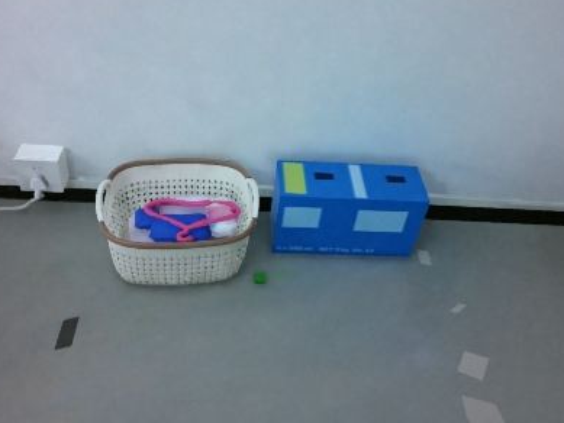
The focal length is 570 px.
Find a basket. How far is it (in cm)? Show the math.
Pixel: (138, 275)
Edge pixels: (98, 221), (256, 221)
Span in pixels = 256 - 98 = 158 px
True span ≈ 28.9 cm
Depth = focal length * true span / span in pixels = 570 * 28.9 / 158 = 104.3 cm
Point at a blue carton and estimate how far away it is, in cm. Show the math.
Pixel: (318, 226)
Edge pixels: (271, 206), (426, 213)
Span in pixels = sqrt((426 - 271)^2 + (213 - 206)^2) = 155 px
True span ≈ 31.8 cm
Depth = focal length * true span / span in pixels = 570 * 31.8 / 155 = 116.9 cm
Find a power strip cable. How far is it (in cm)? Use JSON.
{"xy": [41, 183], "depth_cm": 115.5}
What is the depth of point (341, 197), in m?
1.13
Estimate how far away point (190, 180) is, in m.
1.22
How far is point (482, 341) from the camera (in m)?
1.10
